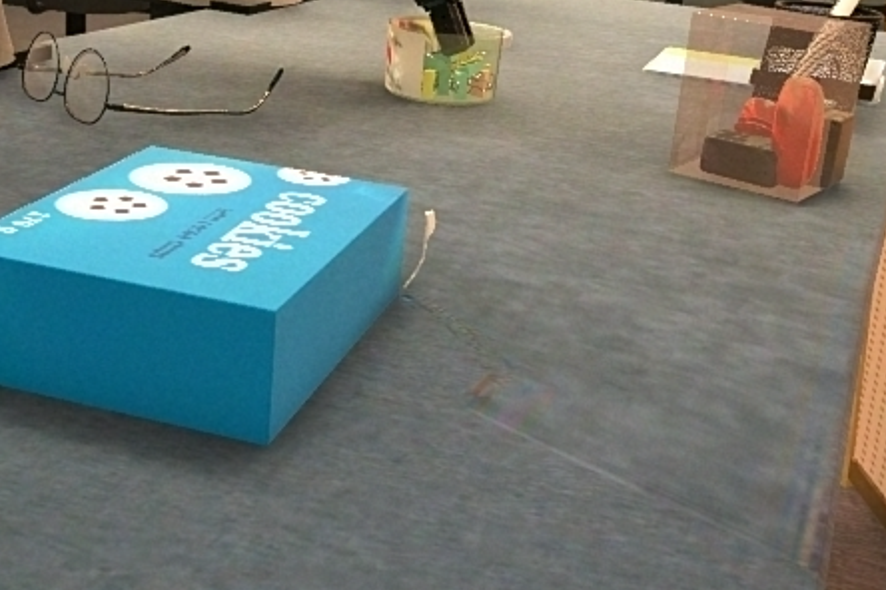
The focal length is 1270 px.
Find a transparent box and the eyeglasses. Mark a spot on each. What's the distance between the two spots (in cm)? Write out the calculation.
Transparent box: at (775, 140), depth ≈ 80.7 cm
Eyeglasses: at (78, 94), depth ≈ 85.6 cm
Gap in the image plane ≈ 45.5 cm
Depth gap = 85.6 - 80.7 = 4.9 cm
Straight-line distance = √(gap in the image plane² + depth gap²) = √(45.5² + 4.9²) = 45.8 cm
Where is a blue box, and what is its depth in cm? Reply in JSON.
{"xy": [112, 303], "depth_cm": 44.9}
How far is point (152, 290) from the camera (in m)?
0.442
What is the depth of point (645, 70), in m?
1.186
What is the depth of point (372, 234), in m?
0.533
